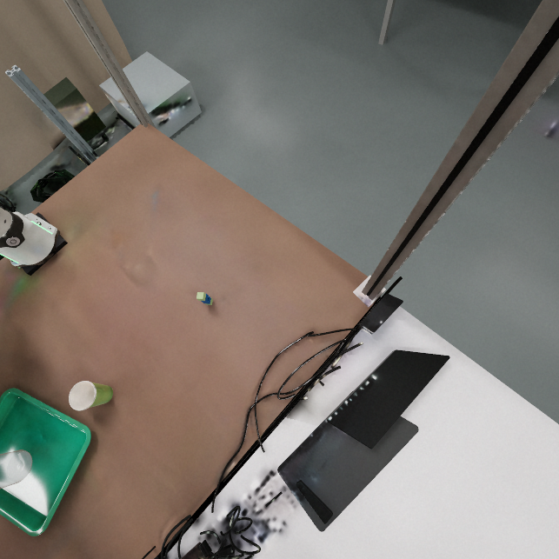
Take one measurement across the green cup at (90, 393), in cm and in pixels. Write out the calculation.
Actual span ≈ 7.3 cm
Opposite edges: (86, 380), (94, 406)
Span in pixels = sqrt((94 - 86)^2 + (406 - 380)^2) = 27 px
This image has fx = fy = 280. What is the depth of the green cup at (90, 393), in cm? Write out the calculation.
Depth = focal length * actual span / span in pixels = 280 * 7.3 / 27 = 75.7 cm
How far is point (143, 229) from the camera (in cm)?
100.1
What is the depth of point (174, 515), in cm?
69.5
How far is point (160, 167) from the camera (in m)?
1.091
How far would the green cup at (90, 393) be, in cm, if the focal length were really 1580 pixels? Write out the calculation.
Depth = focal length * actual span / span in pixels = 1580 * 7.3 / 27 = 427.2 cm
